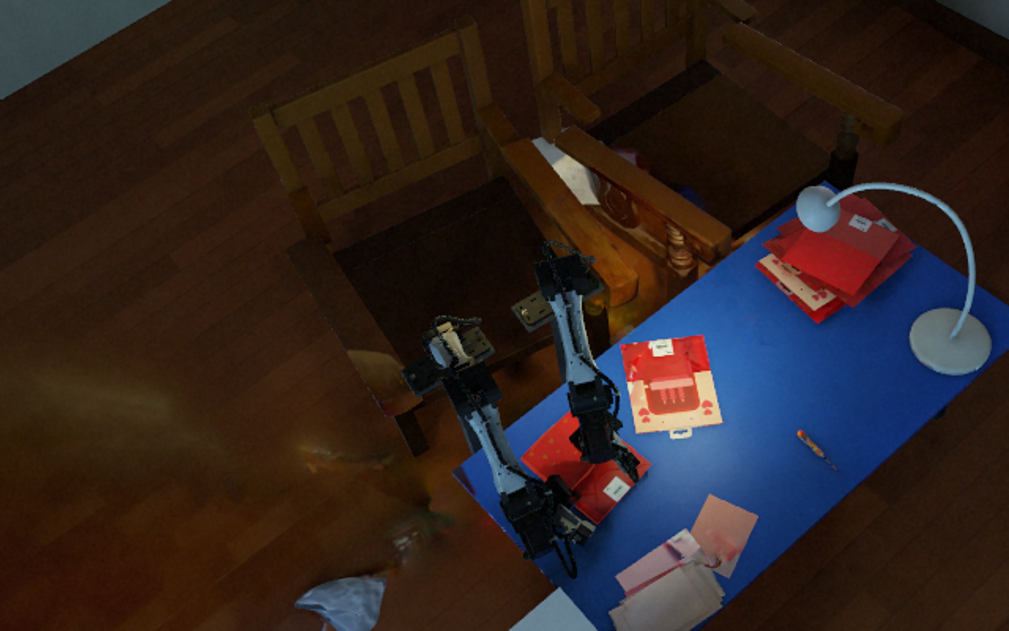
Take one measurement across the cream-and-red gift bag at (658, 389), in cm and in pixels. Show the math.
Physical span ≈ 19.2 cm
Edges: (629, 395), (712, 380)
Span in the image = √((712 - 629)² + (395 - 380)²) = 84 px
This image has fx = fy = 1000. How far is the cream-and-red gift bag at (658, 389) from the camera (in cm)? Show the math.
Distance = focal length × physical span / span in the image = 1000 × 19.2 / 84 = 228.6 cm
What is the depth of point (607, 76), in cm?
300.5
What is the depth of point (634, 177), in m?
2.58
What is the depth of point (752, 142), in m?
2.97
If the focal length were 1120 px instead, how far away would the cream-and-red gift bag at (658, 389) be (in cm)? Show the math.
Distance = focal length × physical span / span in the image = 1120 × 19.2 / 84 = 256.0 cm
